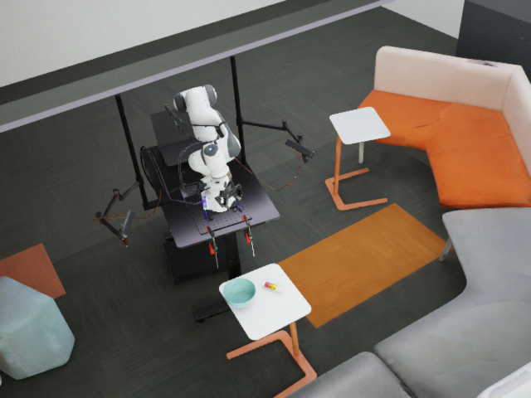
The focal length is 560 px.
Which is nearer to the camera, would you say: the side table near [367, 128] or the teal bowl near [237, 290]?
teal bowl

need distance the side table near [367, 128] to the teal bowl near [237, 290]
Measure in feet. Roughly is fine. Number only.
6

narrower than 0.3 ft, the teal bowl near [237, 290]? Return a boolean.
false

